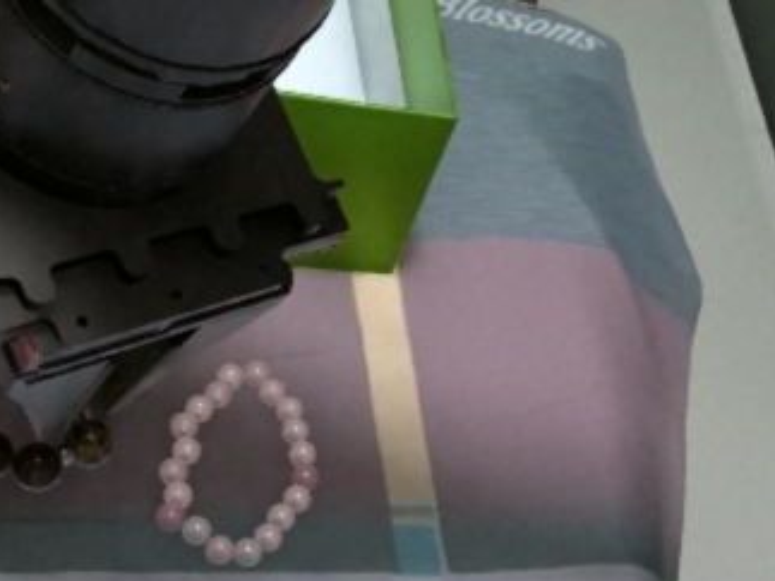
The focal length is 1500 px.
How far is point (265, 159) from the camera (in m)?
0.31
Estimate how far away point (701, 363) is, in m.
1.16
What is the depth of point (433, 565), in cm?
43.8
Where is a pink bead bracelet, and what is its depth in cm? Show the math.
Position in the image: (224, 375)
Endpoints: (175, 417), (300, 511)
Apparent size = √((300 − 175)² + (511 − 417)²) = 156 px
Actual size ≈ 4.4 cm
Depth = focal length × actual size / apparent size = 1500 × 4.4 / 156 = 42.3 cm
